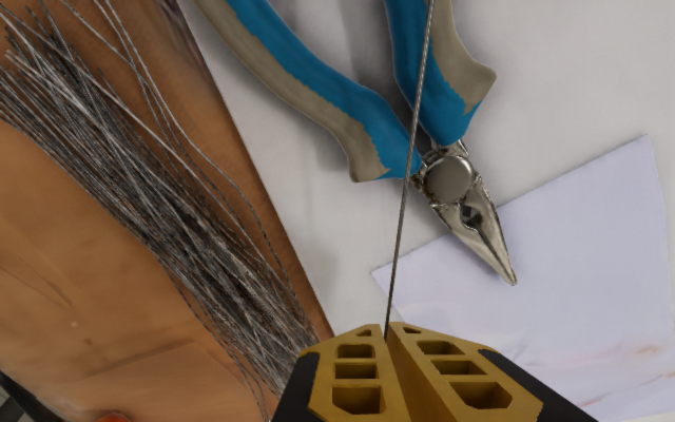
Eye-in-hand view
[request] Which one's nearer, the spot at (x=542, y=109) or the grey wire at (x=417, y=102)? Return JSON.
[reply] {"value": "grey wire at (x=417, y=102)"}
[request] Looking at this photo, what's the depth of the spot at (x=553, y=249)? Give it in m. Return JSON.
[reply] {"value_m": 0.118}
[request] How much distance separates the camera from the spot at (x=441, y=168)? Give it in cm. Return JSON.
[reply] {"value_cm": 9.0}
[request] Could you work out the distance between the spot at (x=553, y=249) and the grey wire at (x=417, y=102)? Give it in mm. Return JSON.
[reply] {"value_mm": 100}
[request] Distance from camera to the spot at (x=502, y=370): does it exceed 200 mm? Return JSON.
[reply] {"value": false}
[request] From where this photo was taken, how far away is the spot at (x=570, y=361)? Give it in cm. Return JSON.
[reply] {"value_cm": 15.3}
